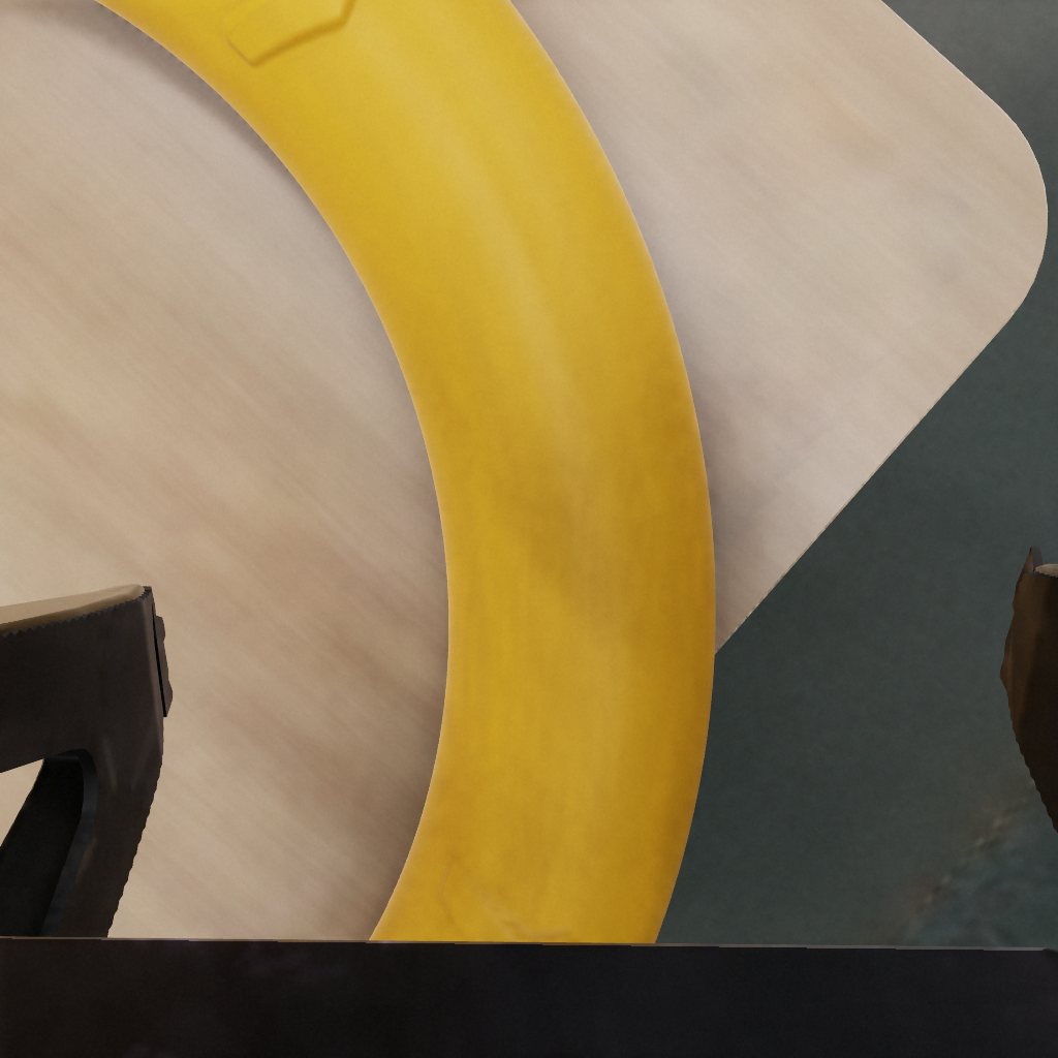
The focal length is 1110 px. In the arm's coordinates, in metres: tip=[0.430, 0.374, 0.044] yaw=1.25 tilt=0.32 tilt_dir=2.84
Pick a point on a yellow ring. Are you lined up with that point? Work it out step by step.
Yellow ring: pixel (537, 775)
Going straight down, the gripper lands at: (575, 578)
Gap right in the image ≈ -0.005 m
Gap up in the image ≈ -0.027 m
Image right, in the arm's axes = (cos(yaw), sin(yaw)) = (cos(1.25), sin(1.25)) = (0.315, 0.949)
Image up, in the arm's axes = (-sin(yaw), cos(yaw)) = (-0.949, 0.315)
Move = gap right * image right + gap up * image up = -0.005 * (0.315, 0.949) + (-0.027) * (-0.949, 0.315) = (0.024, -0.013) m
New position = tip + move = (0.430, 0.374) + (0.024, -0.013) = (0.454, 0.361) m
Distance to move = sqrt(0.024^2 + (-0.013)^2) = 0.027 m
Lined up (within 0.02 m)? 0.027 >= 0.02, so no
